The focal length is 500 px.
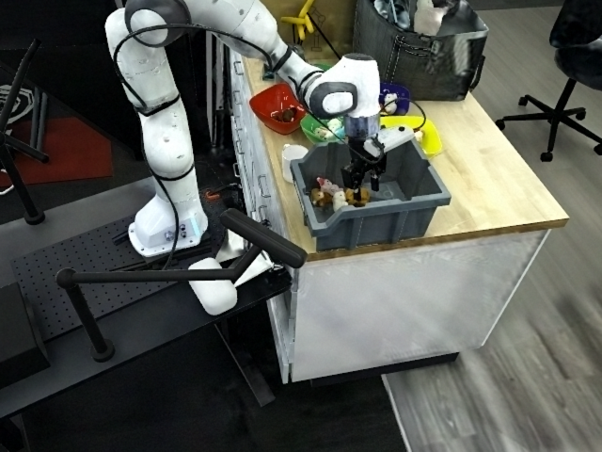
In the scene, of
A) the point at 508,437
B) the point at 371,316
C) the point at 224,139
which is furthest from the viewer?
the point at 224,139

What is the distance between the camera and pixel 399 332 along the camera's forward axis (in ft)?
5.899

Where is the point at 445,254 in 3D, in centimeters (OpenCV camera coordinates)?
(43.1, 8.6, 150.5)

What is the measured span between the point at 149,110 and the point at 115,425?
1274 mm

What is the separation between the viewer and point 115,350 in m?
1.239

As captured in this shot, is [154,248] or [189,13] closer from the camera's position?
[189,13]

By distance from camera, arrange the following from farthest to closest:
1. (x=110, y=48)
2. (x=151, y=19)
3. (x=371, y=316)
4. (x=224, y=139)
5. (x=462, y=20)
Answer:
(x=224, y=139) > (x=462, y=20) > (x=371, y=316) > (x=110, y=48) > (x=151, y=19)

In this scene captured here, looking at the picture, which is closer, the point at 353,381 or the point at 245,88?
the point at 353,381

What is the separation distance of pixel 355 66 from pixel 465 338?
4.135 feet

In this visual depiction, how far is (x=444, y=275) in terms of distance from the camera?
62.48 inches

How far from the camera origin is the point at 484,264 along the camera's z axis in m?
1.589

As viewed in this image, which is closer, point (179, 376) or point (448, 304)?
point (448, 304)

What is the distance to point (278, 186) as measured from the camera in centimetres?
150.8

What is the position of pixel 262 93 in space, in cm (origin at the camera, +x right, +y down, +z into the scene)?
(-12.9, -44.9, 171.1)

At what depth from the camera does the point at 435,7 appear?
5.834 ft

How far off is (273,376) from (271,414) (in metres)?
0.158

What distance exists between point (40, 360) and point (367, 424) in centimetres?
121.8

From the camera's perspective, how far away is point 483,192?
152.8cm

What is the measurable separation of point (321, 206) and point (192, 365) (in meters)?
1.015

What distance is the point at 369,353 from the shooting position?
1.865 m

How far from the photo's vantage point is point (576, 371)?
6.902 feet

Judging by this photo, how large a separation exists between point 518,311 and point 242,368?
1.283m

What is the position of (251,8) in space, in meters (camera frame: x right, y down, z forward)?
(-0.095, -0.416, 0.968)
